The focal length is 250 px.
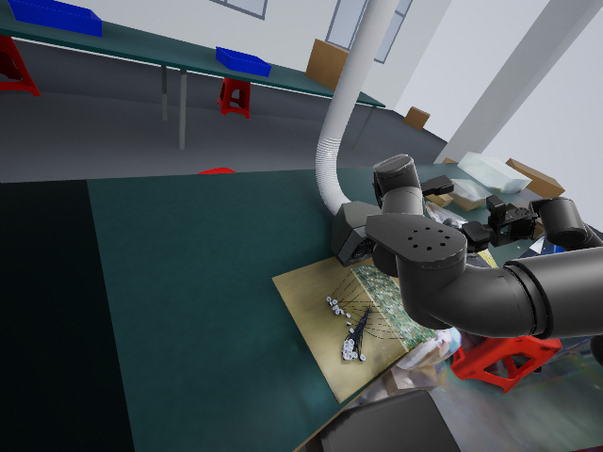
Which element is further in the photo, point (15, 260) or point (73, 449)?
point (15, 260)

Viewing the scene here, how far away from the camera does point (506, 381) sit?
4.880 feet

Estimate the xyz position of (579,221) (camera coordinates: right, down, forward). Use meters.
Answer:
(0.701, -0.011, 0.636)

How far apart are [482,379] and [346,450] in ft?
3.68

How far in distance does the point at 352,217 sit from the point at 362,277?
19.1 centimetres

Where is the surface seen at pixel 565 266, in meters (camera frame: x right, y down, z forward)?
(0.263, 0.040, 0.252)

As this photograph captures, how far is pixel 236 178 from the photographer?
1003 mm

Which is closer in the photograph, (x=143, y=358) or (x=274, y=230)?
(x=143, y=358)

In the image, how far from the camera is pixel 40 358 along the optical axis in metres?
0.42

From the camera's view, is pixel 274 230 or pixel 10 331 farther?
pixel 274 230

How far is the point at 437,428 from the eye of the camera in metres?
1.01

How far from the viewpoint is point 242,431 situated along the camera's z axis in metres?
0.43

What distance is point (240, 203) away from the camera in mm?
892

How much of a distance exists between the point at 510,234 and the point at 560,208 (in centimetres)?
12.4

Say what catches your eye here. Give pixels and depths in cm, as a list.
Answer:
- pale box [493, 169]: 201.8 cm
- fume extractor [349, 239]: 79.1 cm
- green circuit board panel [387, 292]: 78.8 cm

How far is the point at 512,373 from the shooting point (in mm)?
1580

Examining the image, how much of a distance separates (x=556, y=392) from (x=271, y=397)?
2260 millimetres

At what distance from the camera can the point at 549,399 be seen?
1.62 m
